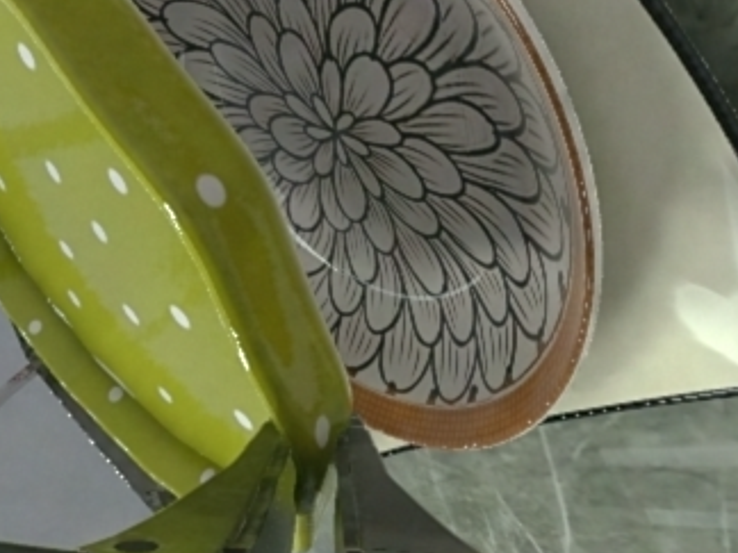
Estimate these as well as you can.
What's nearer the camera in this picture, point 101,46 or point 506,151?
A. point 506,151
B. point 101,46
B. point 101,46
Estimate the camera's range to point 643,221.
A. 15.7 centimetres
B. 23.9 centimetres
A. 15.7 centimetres
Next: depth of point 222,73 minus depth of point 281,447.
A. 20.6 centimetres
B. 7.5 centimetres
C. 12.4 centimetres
C. 12.4 centimetres
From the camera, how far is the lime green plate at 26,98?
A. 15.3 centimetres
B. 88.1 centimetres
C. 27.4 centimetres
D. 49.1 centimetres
A. 15.3 centimetres
